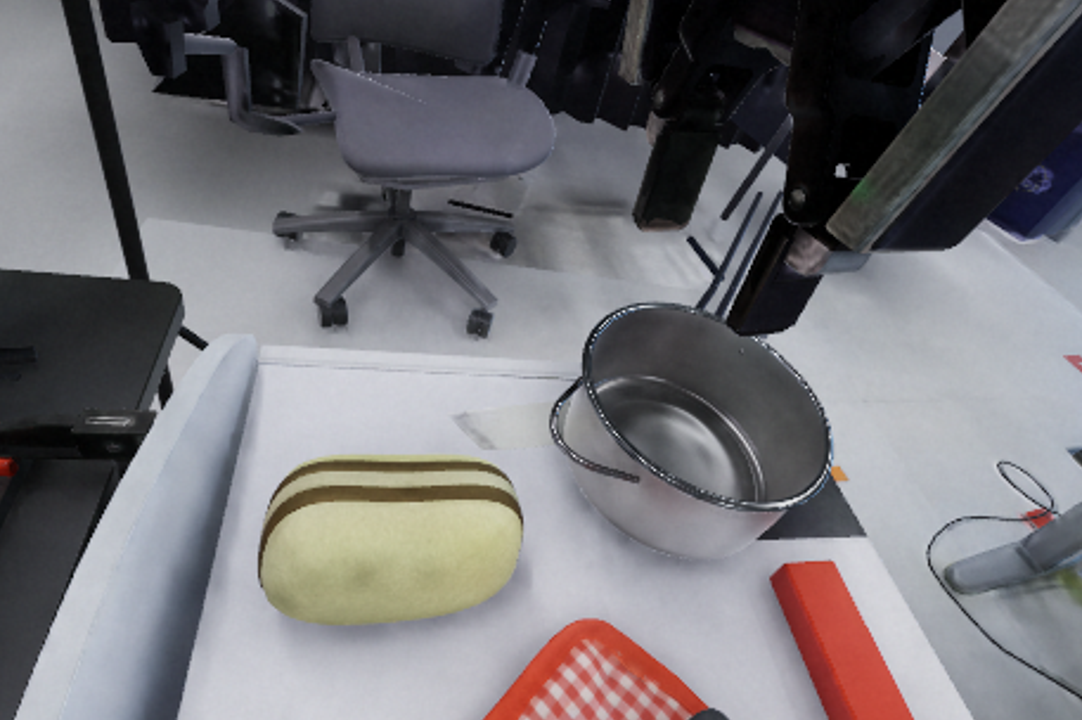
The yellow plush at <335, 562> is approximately 54 millimeters in width.
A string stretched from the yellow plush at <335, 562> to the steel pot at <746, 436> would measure 228 millimeters.
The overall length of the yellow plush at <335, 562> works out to 82 millimeters.
